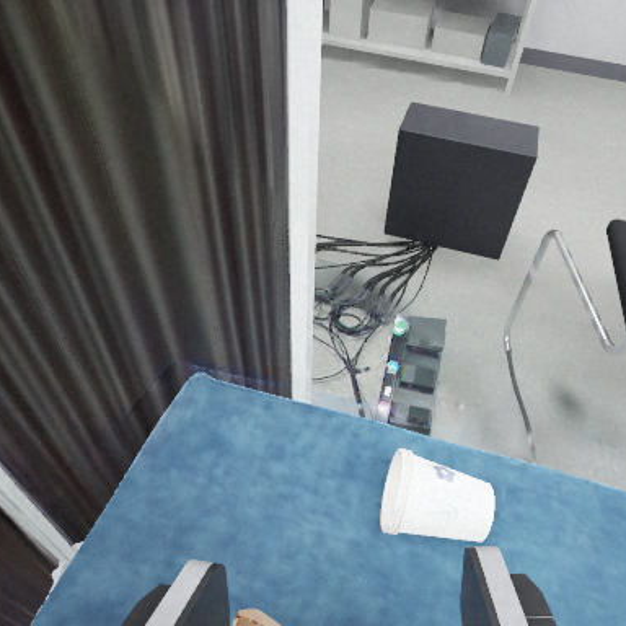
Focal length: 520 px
Question: Moving forward 16 centimetres along where it's aimed, does the hand stay short of the white cup at 458,504?
Answer: Yes

Question: On which side, left or right, of the fingers is the paper cup at 387,512?
Answer: Right

Question: What's the lateral misalignment of the white cup at 458,504 relative to the jaws (centimeters)? No need to be exact. Don't use digits.
Answer: Nine centimetres to the right

